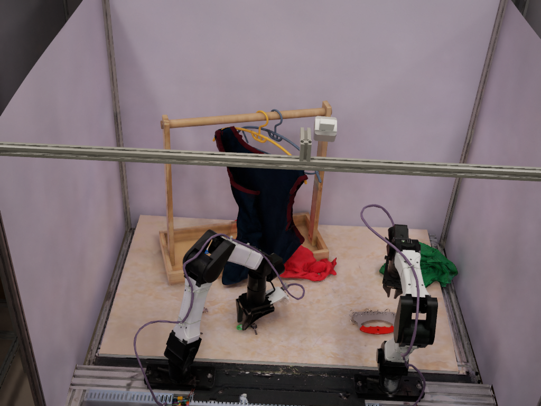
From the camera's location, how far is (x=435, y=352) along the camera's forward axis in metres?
2.134

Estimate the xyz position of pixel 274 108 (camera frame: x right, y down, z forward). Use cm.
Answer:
(1.4, -33.1, 238.7)

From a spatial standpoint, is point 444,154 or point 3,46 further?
point 3,46

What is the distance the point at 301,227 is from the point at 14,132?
1370mm

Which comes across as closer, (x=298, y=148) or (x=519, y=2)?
(x=298, y=148)

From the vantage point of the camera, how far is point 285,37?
2241 millimetres

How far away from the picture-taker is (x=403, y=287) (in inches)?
68.92

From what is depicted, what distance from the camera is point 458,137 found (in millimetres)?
2428

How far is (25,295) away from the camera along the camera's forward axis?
5.091ft

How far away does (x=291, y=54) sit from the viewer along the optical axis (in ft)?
7.459

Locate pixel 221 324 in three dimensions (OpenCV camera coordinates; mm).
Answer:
(-157, 390, 2198)

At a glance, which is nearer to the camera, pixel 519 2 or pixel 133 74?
pixel 133 74

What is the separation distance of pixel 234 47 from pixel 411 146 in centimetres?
72.5

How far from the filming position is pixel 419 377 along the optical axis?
202.0 cm

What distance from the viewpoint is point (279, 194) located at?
226.9cm

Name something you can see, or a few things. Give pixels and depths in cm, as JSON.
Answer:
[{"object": "blue grey clothes hanger", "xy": [275, 138], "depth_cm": 223.6}, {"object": "yellow clothes hanger", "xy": [265, 125], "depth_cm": 217.8}]

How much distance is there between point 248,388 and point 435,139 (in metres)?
1.101

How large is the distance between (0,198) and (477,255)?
4.983 ft
